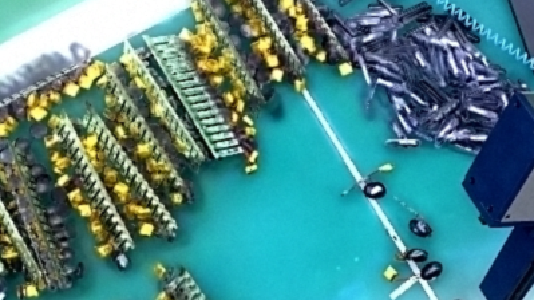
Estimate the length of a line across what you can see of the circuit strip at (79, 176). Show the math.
True span ≈ 13.6 cm
Endpoints: (50, 118), (128, 271)
Span in pixels = √((128 - 50)² + (271 - 118)²) = 172 px
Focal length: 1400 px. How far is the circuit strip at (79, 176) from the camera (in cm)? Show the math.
Distance = focal length · true span / span in pixels = 1400 · 13.6 / 172 = 110.7 cm
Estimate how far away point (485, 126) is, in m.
1.108
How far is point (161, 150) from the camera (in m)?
1.071
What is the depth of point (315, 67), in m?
1.123
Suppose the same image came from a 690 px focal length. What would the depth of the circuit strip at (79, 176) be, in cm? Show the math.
Distance = focal length · true span / span in pixels = 690 · 13.6 / 172 = 54.6 cm
